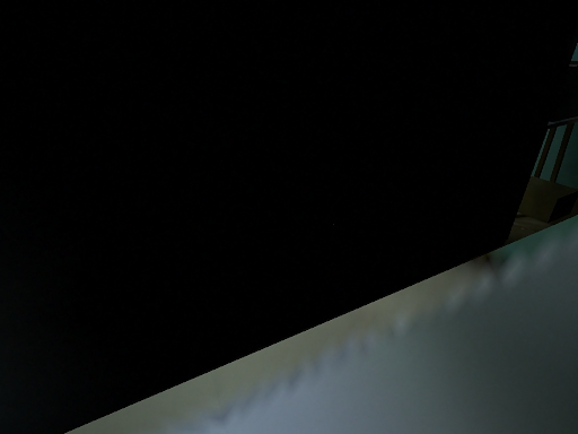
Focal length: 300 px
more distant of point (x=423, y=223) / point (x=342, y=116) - point (x=423, y=223)
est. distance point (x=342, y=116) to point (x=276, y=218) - 41.3cm
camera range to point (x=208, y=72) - 77.4cm
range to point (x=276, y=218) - 105.9cm
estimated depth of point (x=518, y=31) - 118.6cm
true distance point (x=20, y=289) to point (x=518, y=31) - 191.3cm
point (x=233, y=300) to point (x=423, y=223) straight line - 96.2cm
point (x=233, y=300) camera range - 113.0cm
